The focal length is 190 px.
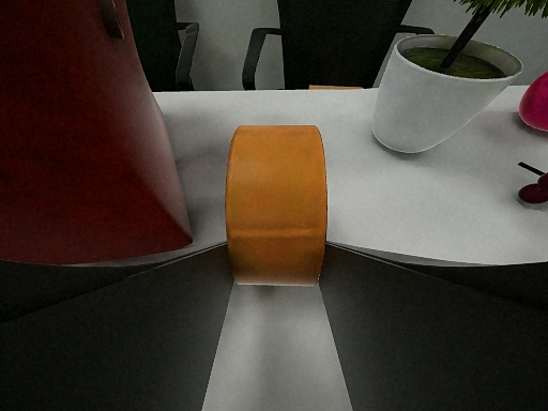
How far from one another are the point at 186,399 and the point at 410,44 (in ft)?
0.99

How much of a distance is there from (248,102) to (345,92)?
149 millimetres

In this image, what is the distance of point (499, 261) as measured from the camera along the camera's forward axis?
0.495 feet

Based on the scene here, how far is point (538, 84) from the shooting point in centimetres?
21.9

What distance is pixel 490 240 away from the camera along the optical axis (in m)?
0.16

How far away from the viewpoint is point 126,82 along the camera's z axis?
0.10 metres

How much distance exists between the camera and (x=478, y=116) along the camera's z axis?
0.26m

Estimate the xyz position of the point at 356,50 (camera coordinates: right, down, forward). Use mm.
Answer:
(299, -557, 689)

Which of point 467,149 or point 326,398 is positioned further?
point 467,149

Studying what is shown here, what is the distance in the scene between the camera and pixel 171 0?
605 millimetres

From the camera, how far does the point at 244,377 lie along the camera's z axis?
0.11 m

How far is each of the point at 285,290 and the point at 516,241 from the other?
198 millimetres

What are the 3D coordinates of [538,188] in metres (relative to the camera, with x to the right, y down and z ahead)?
(0.232, -0.014, 0.167)

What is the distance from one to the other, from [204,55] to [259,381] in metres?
1.12

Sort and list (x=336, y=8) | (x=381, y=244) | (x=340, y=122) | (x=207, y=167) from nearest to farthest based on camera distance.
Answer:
(x=381, y=244) < (x=207, y=167) < (x=340, y=122) < (x=336, y=8)

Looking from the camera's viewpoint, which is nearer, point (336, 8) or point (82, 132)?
point (82, 132)

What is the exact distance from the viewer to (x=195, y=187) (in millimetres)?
194

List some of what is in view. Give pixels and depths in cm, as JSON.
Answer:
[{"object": "orange tape roll", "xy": [290, 203], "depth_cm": 7.5}, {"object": "green plant", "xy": [438, 80], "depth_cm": 14.6}, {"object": "dark red fruits", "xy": [539, 189], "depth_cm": 16.7}]
